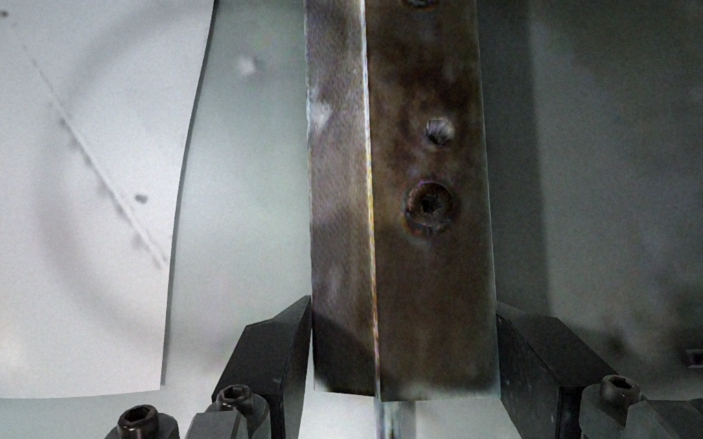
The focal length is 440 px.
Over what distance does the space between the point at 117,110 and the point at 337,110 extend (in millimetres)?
99

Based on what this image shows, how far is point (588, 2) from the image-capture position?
5.90 inches

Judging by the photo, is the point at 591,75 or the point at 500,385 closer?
the point at 500,385

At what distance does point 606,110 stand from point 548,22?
36 mm

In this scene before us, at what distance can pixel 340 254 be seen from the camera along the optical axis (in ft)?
0.369

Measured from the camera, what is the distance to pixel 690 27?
14.5 cm

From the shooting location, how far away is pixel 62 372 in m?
0.158

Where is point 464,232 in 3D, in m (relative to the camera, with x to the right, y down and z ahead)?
(0.027, 0.003, 0.105)

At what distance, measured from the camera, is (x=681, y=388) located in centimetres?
13.5

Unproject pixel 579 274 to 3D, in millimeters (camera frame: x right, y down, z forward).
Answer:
(74, 18, 142)

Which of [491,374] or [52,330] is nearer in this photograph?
[491,374]

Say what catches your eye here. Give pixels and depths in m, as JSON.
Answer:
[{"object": "rusty perforated metal bar", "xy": [376, 64], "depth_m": 0.110}]

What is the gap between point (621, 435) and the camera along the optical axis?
0.199 ft

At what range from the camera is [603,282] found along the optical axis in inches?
5.54

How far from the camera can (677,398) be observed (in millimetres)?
135

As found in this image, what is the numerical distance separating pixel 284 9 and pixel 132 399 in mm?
153
